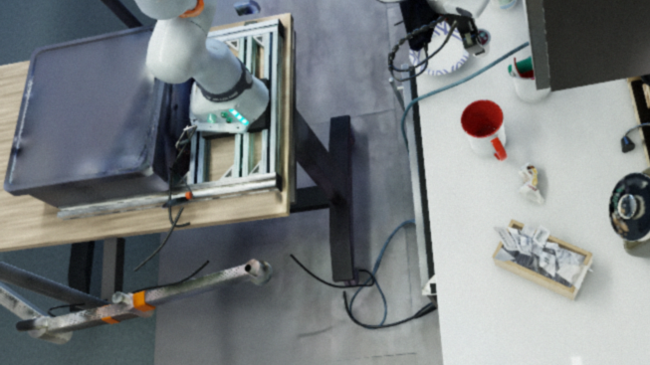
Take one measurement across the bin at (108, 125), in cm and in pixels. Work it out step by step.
Real span: about 46.1 cm
Edges: (73, 40), (97, 200)
Span in the image = sqrt((97 - 73)^2 + (200 - 40)^2) = 162 px
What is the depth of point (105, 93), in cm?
190.0
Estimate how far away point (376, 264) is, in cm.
252.2
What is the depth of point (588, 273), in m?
1.469
